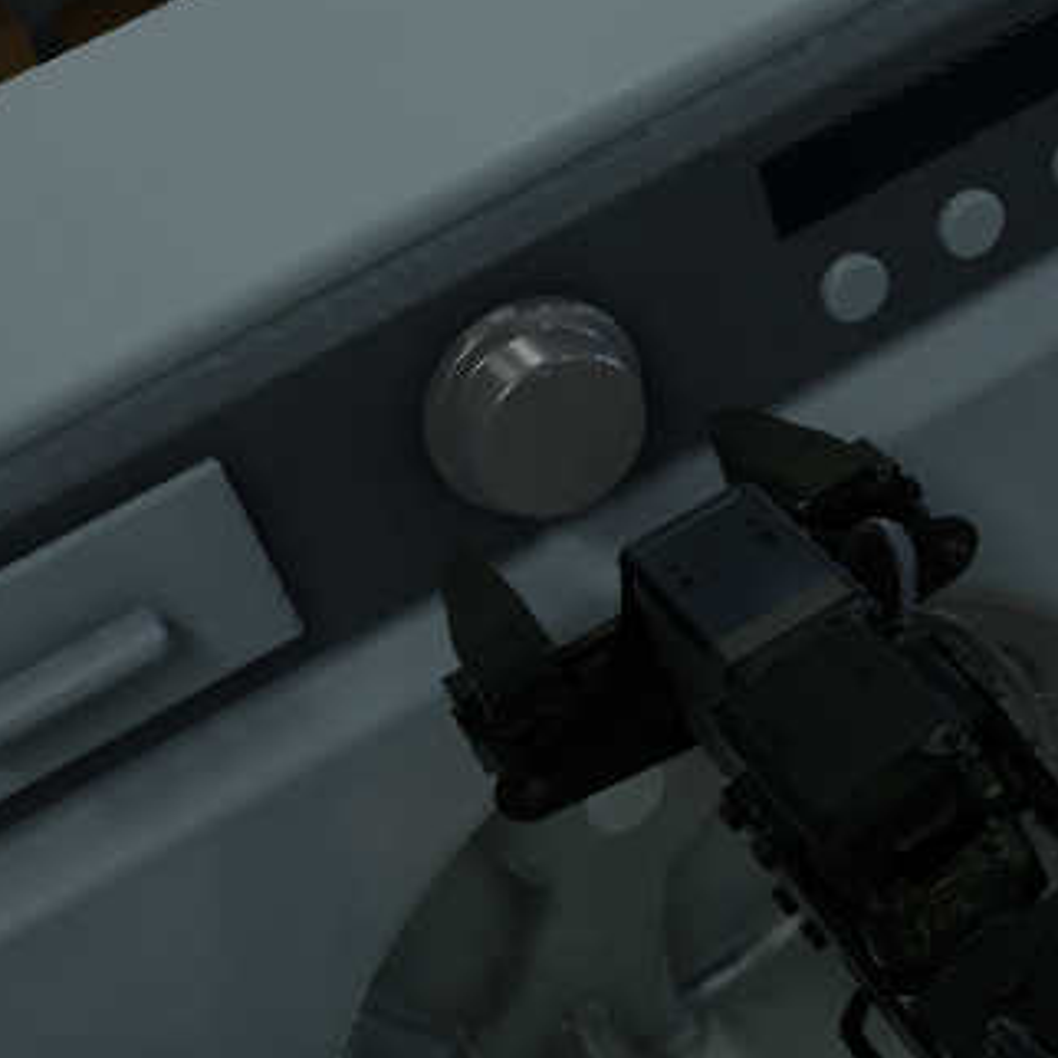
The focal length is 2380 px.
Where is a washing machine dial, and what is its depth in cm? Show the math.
Location: (504, 438)
Edges: (423, 407), (644, 407)
Size in pixels = 644 - 423 = 221 px
Real size ≈ 4.6 cm
Distance from the camera = focal length · real size / size in pixels = 2380 · 4.6 / 221 = 49.5 cm
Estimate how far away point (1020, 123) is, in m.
0.533
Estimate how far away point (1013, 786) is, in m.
0.363
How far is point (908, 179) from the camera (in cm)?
52.7
